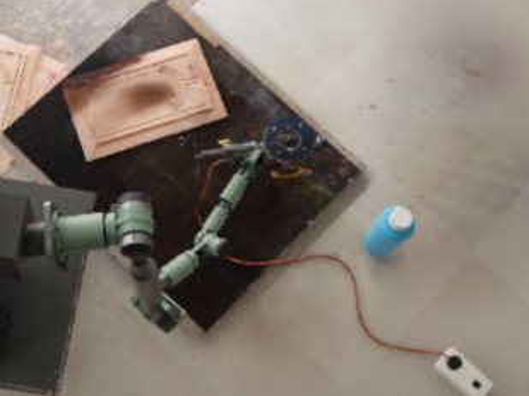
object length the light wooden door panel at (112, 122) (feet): 1.6
